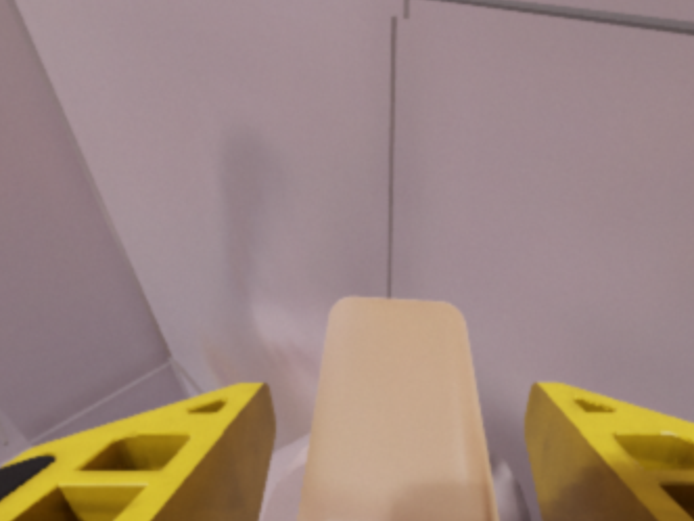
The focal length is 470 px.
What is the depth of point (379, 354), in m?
0.093
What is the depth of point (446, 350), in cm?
9.4
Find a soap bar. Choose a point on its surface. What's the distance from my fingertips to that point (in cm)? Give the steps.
Where the fingertips would meet: at (400, 405), depth ≈ 9.4 cm
Soap bar: at (421, 496), depth ≈ 7.1 cm
Forward = object depth - fingertip depth = 7.1 - 9.4 = -2.3 cm
Right of the fingertips ≈ 0.3 cm
Down from the fingertips ≈ 0.8 cm
Total distance = √(forward² + right² + down²) = √((-2.3)² + 0.3² + 0.8²) = 2.5 cm
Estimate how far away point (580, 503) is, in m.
0.070
